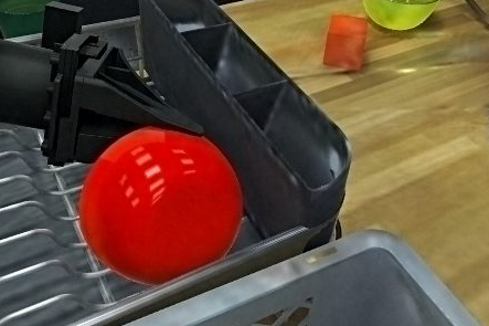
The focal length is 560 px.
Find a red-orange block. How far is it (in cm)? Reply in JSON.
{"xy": [352, 30], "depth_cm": 71.1}
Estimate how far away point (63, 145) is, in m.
0.361
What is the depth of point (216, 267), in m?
0.331
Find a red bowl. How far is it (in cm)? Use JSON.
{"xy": [195, 210], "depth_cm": 34.8}
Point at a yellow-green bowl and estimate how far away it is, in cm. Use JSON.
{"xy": [394, 2], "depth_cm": 76.7}
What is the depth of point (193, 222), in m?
0.350
